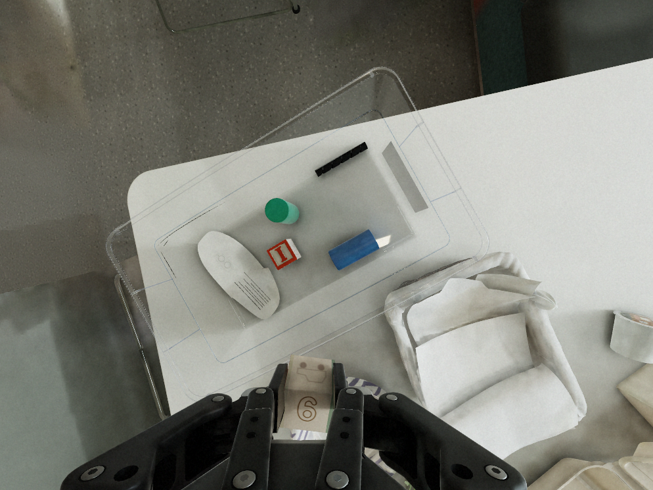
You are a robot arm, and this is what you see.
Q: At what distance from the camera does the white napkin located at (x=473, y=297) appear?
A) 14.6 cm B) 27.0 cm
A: B
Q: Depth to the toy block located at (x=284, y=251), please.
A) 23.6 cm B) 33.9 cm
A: B
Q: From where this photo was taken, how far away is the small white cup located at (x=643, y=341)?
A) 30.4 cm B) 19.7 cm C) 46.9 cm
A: A
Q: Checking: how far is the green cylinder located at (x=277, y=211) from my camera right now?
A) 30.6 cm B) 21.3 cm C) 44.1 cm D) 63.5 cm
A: A
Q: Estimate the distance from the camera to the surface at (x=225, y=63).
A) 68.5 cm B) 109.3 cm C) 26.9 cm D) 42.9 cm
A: B
